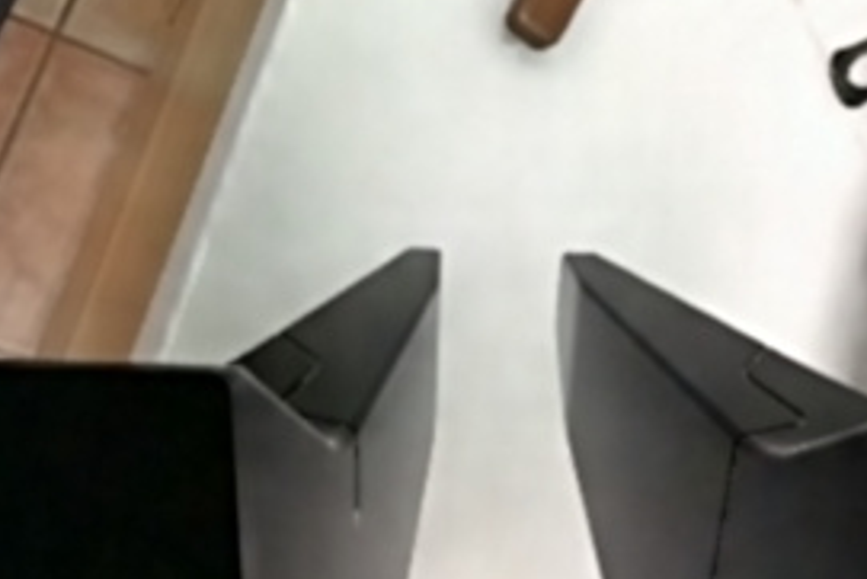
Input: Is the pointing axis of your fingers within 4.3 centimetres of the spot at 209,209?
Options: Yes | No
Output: No
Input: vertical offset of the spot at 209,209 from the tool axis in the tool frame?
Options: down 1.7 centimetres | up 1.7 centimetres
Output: down 1.7 centimetres
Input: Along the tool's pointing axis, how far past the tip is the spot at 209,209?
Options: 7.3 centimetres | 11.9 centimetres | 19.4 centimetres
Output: 7.3 centimetres
